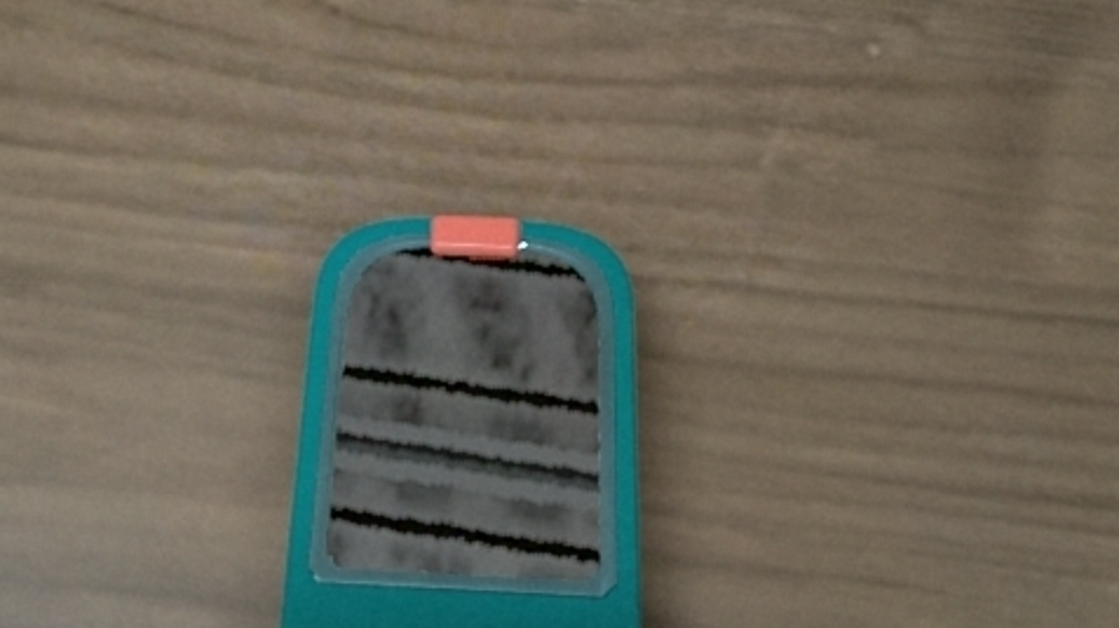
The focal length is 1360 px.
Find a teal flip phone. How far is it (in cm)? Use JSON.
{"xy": [442, 333], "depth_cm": 20.9}
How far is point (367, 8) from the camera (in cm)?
26.4
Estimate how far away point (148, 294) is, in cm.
24.0
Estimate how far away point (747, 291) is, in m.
0.23
